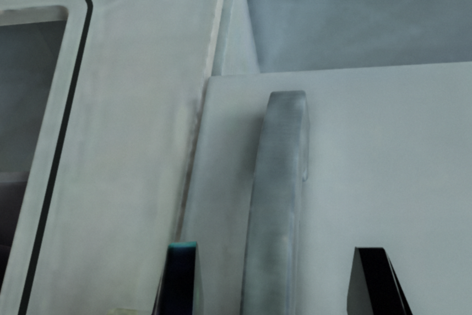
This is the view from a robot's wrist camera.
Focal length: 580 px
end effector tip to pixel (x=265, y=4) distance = 0.224 meters
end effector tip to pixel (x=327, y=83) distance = 0.108 meters
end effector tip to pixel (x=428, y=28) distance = 0.240 meters
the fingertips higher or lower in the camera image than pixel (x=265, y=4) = lower
